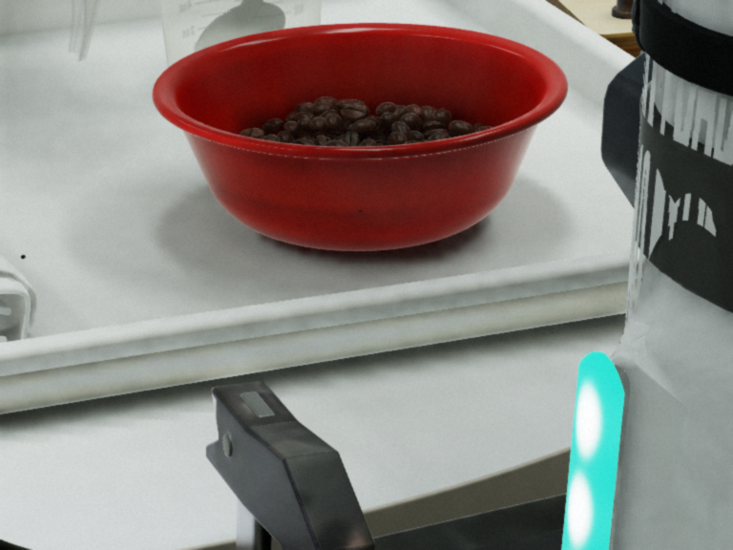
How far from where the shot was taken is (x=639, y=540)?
0.670 meters

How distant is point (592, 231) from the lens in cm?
112.8

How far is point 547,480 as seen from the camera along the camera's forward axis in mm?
949

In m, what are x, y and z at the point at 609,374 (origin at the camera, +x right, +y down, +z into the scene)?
(0.056, 0.023, 0.656)

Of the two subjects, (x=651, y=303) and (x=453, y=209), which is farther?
(x=453, y=209)

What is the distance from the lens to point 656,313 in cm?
66.0

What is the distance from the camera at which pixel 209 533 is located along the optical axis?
89.7cm

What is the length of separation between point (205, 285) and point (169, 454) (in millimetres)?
141

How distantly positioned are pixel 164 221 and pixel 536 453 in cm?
25.3

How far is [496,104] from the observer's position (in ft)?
3.826

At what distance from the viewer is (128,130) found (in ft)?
4.103

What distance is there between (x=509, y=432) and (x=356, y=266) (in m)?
0.153

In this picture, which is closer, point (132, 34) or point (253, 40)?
point (253, 40)

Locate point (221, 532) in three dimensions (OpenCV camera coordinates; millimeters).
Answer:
(-45, 81, 898)

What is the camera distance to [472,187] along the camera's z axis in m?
1.088

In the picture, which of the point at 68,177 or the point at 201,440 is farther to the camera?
the point at 68,177

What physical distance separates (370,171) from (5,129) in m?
0.251
